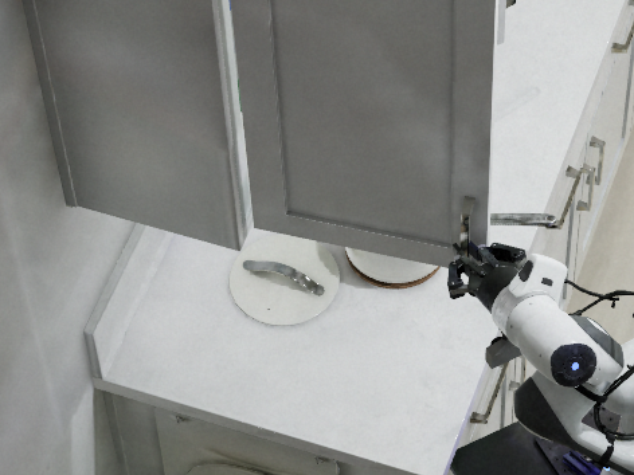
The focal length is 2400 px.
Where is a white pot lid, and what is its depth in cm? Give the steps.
Position in the image: (309, 286)
Edges: (231, 269), (336, 292)
Size in the image = sqrt((336 - 231)**2 + (292 - 269)**2) = 107 px
Actual size ~ 20.2 cm
Depth = focal length * actual size / size in the image = 2400 * 20.2 / 107 = 453.1 cm
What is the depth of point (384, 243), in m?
3.75
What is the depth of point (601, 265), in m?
5.51
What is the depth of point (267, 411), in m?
4.25
